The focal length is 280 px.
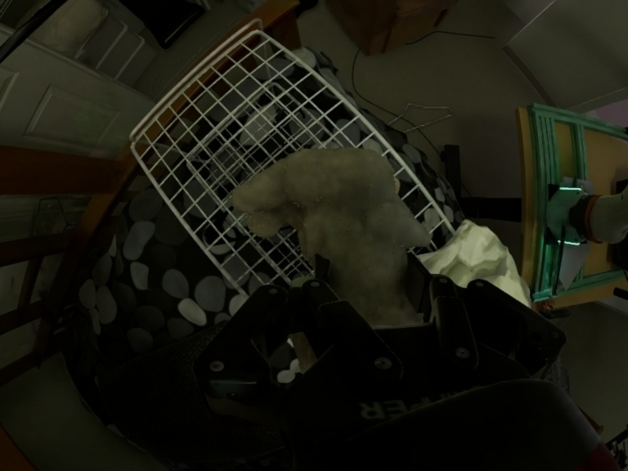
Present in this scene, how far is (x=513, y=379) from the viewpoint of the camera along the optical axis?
0.207ft

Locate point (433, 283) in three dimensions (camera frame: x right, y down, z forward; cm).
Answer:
(5.6, 2.2, 12.1)

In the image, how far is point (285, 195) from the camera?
0.170 meters

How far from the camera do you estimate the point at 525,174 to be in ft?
1.999

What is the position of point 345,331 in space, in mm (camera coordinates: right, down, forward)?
(10, 30, 83)

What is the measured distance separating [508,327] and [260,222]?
0.543 ft

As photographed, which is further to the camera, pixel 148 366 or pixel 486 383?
pixel 148 366

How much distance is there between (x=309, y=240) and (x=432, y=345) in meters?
0.098

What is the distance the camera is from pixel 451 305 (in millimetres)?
95

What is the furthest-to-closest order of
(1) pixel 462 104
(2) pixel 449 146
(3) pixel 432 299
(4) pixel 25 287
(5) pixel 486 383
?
(1) pixel 462 104, (2) pixel 449 146, (4) pixel 25 287, (3) pixel 432 299, (5) pixel 486 383

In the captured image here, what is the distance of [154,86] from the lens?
55.99 inches

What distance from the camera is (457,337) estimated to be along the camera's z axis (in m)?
0.077

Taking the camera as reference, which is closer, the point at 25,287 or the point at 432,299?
the point at 432,299

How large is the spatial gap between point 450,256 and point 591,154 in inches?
34.25

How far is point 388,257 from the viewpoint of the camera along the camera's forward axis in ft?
0.470

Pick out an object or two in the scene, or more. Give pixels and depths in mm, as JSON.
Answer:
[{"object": "wire shelf", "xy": [169, 203], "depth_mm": 322}]

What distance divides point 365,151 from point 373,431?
13.8 centimetres

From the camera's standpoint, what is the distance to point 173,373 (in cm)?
62.2
